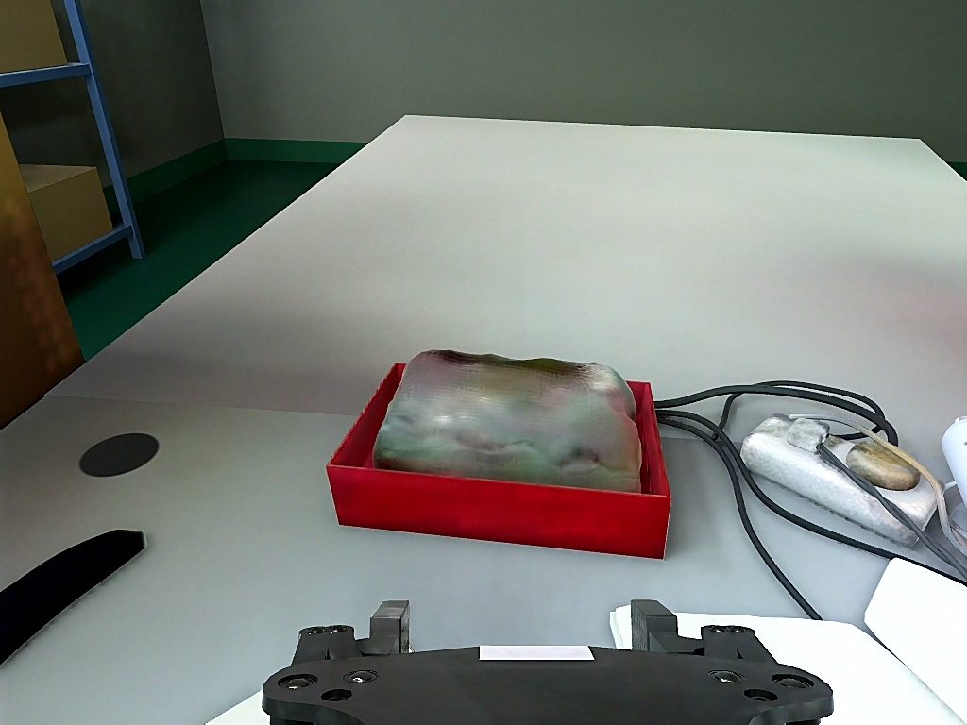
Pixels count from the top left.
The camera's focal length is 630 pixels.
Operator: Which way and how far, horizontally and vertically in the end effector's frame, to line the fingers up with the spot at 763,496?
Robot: right by 18.5 cm, then up by 1.6 cm
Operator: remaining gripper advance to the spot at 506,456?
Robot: 21.8 cm
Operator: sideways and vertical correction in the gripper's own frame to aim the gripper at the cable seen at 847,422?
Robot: right by 24.5 cm, then up by 6.7 cm
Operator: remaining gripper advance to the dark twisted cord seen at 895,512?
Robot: 22.6 cm
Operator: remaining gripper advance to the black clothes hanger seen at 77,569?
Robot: 20.2 cm
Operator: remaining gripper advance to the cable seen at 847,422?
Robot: 26.9 cm
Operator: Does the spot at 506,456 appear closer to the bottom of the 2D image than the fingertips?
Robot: no
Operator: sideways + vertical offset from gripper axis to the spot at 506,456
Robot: right by 0.4 cm, then up by 4.4 cm
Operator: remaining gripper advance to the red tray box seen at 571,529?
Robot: 23.0 cm
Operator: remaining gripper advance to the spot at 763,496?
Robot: 27.4 cm
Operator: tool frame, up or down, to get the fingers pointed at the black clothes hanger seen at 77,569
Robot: down
